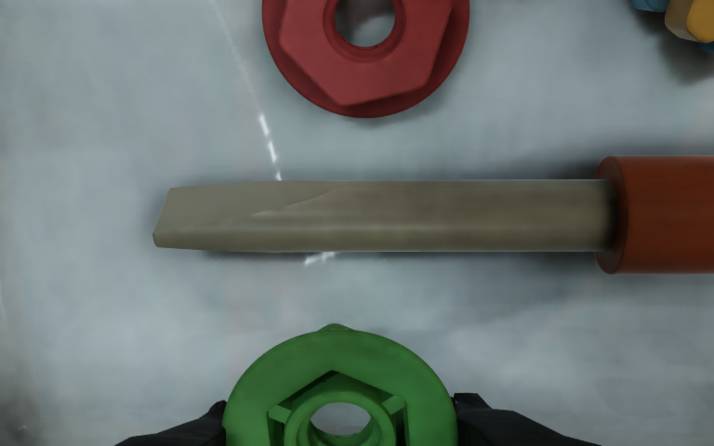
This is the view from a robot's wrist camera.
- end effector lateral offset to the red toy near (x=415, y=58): Right by 1 centimetre
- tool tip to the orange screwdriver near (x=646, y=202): 6 centimetres
